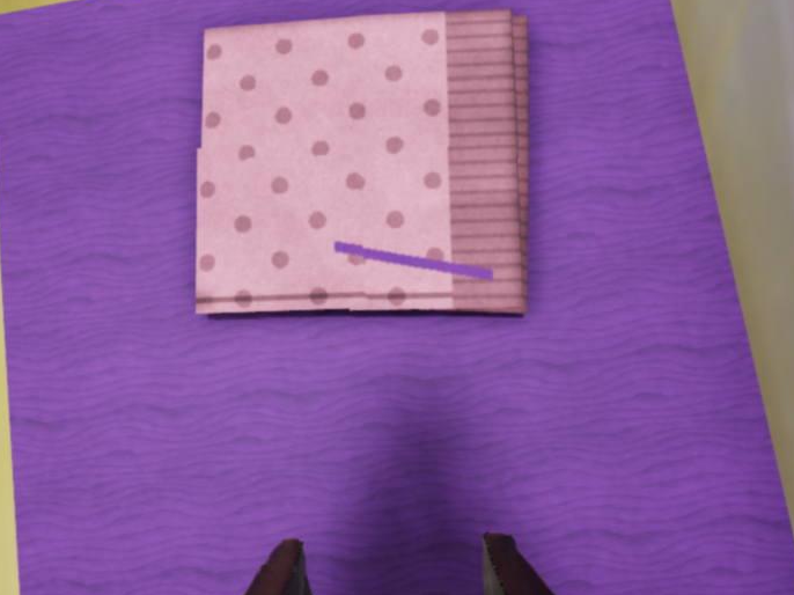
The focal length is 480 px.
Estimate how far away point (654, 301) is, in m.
0.230
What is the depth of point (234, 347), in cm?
24.2
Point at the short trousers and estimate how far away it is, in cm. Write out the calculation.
Position in the image: (424, 185)
Endpoints: (196, 160), (528, 160)
Apparent size = 528 - 196 = 332 px
True size ≈ 16.0 cm
Distance from the camera = focal length · true size / apparent size = 480 · 16.0 / 332 = 23.1 cm
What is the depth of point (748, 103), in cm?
24.5
